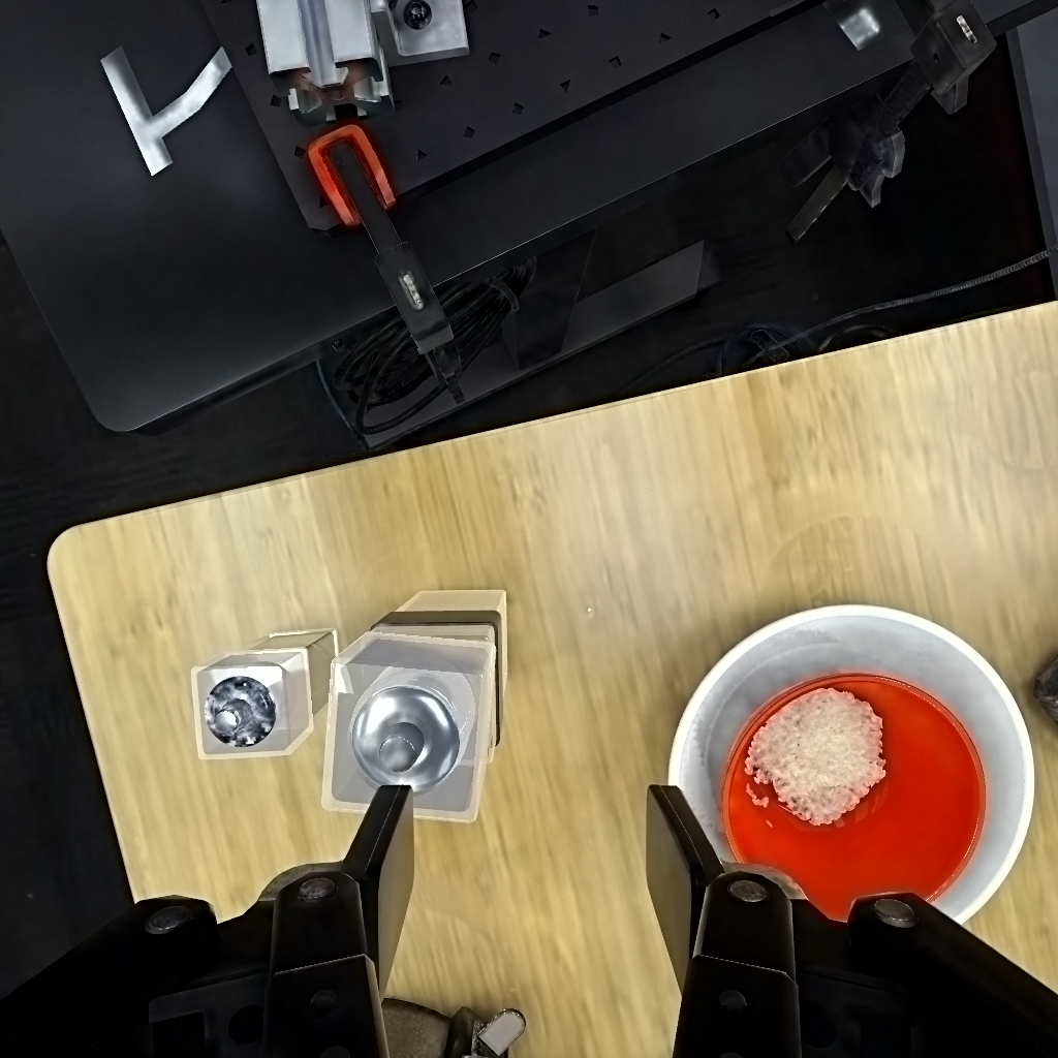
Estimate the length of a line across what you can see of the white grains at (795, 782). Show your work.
True span ≈ 2.1 cm
Edges: (779, 763), (806, 795)
Apparent span = √((806 − 779)² + (795 − 763)²) = 42 px
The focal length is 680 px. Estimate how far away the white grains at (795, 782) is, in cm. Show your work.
Depth = focal length × true span / apparent span = 680 × 2.1 / 42 = 34.0 cm
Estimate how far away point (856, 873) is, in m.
0.315
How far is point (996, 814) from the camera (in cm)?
30.5
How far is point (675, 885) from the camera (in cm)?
11.8
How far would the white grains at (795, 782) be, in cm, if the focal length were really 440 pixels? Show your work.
Depth = focal length × true span / apparent span = 440 × 2.1 / 42 = 22.0 cm
